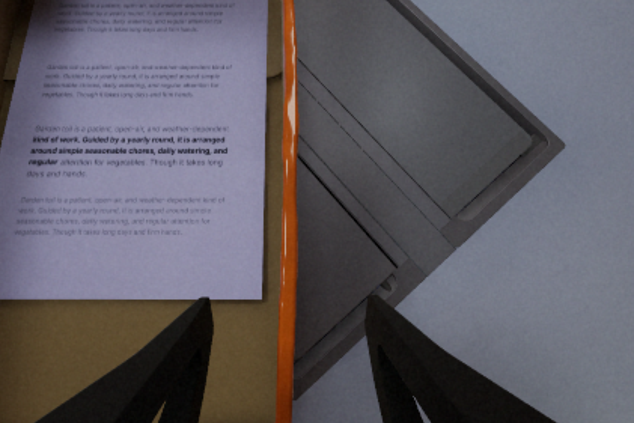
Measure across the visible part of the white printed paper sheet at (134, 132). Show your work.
Actual size ≈ 21.0 cm
Opposite edges: (4, 130), (264, 135)
Size in pixels = √((264 − 4)² + (135 − 130)²) = 260 px
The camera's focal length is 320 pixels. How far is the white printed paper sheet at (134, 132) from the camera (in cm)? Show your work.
Depth = focal length × actual size ÷ size in pixels = 320 × 21.0 ÷ 260 = 25.8 cm
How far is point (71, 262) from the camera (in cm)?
23.6
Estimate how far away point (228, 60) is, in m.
0.275
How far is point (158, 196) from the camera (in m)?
0.247
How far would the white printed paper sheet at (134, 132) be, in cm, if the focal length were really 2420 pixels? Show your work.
Depth = focal length × actual size ÷ size in pixels = 2420 × 21.0 ÷ 260 = 195.5 cm
